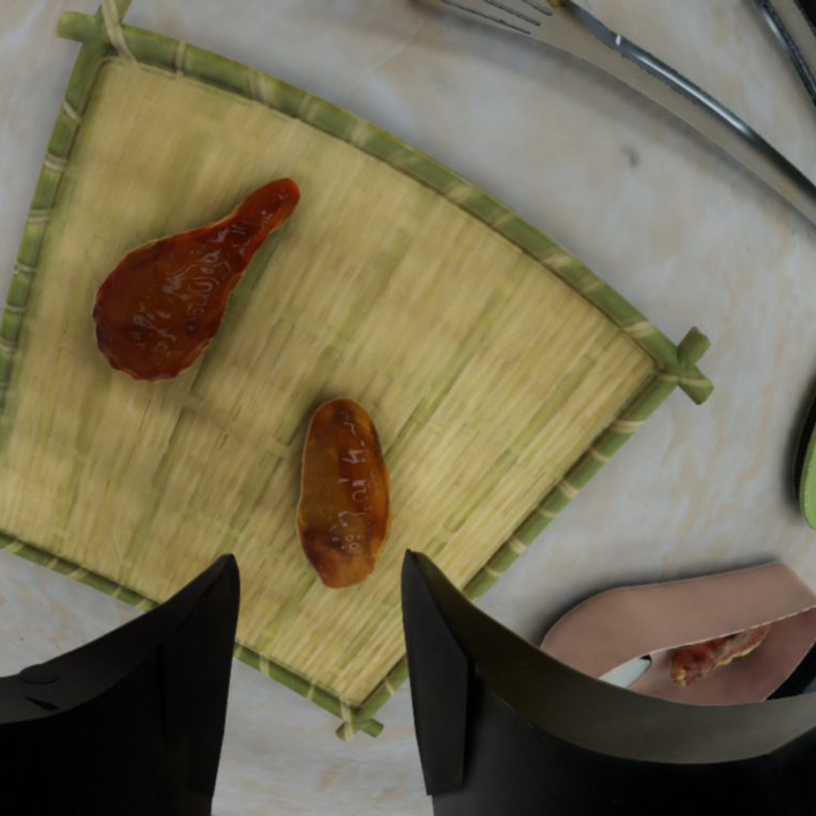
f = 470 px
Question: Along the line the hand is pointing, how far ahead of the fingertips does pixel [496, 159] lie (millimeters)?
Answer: Approximately 83mm

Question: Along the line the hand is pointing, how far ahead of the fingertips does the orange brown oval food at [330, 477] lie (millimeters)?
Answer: Approximately 28mm

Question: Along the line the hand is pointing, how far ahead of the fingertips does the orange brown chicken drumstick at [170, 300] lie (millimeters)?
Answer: Approximately 44mm

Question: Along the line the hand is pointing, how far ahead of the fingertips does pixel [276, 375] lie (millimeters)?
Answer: Approximately 56mm

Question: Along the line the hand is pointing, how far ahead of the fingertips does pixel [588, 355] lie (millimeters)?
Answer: Approximately 46mm

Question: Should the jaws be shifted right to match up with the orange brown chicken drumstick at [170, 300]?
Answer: No

